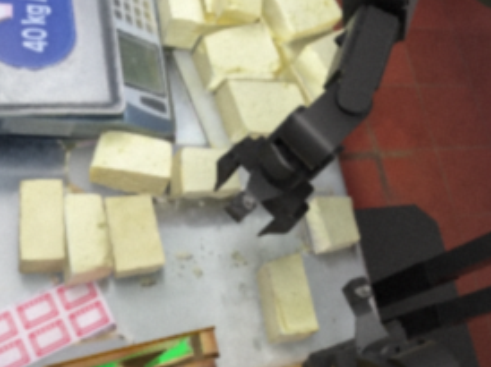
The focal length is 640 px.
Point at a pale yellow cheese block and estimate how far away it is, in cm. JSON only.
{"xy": [94, 233], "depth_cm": 86.1}
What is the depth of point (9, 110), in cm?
82.7
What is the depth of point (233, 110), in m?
1.015
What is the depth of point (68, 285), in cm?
86.6
